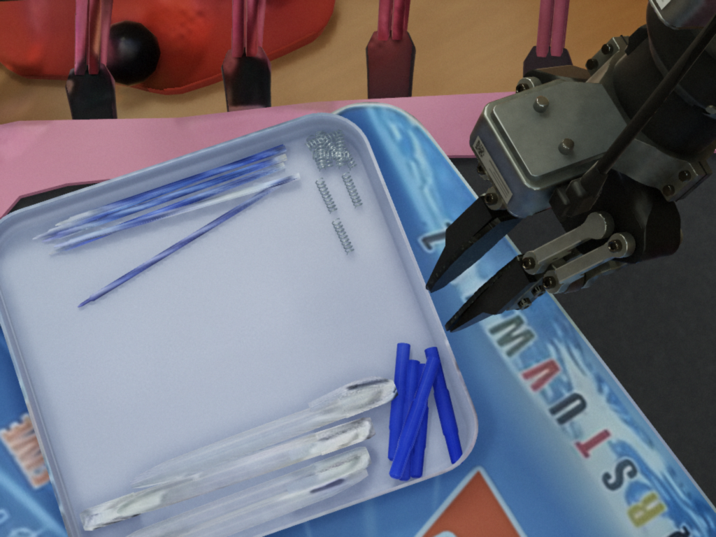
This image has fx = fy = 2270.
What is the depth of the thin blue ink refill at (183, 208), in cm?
106.4
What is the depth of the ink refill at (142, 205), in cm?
106.9
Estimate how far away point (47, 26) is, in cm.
165.7
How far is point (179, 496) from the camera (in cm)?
101.3
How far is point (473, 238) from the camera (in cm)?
97.2
